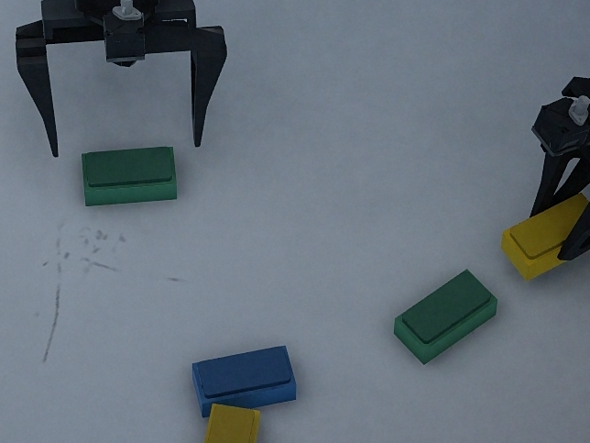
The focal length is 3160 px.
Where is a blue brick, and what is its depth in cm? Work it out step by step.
Location: (215, 379)
Endpoints: (196, 390), (292, 371)
Size in pixels = √((292 - 196)² + (390 - 371)²) = 98 px
Actual size ≈ 6.5 cm
Distance = focal length × actual size / size in pixels = 3160 × 6.5 / 98 = 209.6 cm
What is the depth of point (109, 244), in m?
2.17
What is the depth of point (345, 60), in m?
2.25
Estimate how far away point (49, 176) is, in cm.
220.0
